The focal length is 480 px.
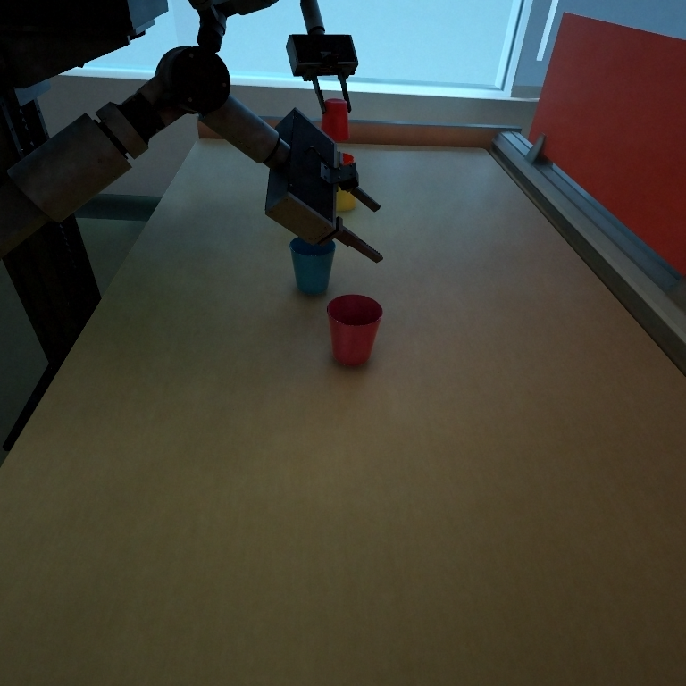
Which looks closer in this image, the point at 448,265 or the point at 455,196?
the point at 448,265

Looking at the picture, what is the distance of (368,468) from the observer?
555 millimetres

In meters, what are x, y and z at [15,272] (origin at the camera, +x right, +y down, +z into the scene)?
(-0.691, -0.148, 1.012)

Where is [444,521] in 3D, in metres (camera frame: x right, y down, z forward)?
(0.107, 0.188, 0.507)

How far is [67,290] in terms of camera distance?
102.2 centimetres

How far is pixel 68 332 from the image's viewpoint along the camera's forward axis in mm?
1084

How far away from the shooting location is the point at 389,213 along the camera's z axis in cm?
110.7

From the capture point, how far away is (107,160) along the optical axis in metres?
0.451

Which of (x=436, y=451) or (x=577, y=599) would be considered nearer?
(x=577, y=599)

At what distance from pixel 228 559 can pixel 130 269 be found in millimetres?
595

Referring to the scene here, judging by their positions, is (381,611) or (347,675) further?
(381,611)

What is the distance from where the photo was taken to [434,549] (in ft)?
1.581

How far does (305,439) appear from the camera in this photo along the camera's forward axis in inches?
22.99

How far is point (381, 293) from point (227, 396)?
34.4 centimetres

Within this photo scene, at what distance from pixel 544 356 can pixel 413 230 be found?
440 millimetres

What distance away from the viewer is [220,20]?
1272 millimetres

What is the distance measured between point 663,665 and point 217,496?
43.8 cm
